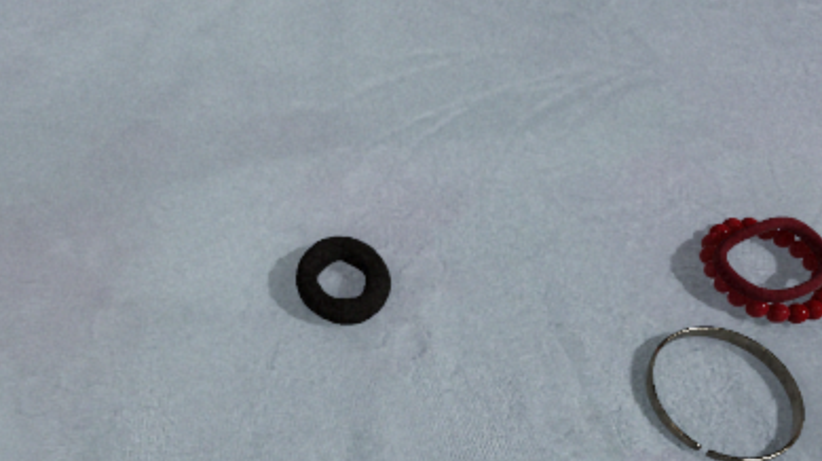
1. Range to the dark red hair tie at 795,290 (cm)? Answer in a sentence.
In this image, the depth of the dark red hair tie at 795,290 is roughly 28.4 centimeters.
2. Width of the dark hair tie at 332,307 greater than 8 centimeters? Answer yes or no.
No.
